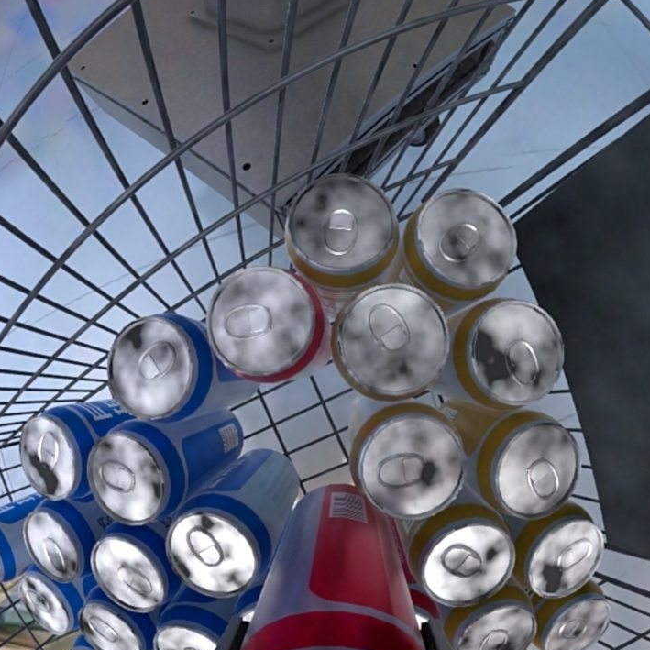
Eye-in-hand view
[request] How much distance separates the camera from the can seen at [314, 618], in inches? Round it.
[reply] approximately 3 in
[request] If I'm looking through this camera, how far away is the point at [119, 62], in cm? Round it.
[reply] approximately 42 cm
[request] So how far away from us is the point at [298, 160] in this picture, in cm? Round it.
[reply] approximately 38 cm
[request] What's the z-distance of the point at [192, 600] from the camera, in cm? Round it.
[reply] approximately 19 cm
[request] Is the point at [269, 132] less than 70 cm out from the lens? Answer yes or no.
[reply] yes
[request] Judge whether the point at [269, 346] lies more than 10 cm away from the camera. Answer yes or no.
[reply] yes
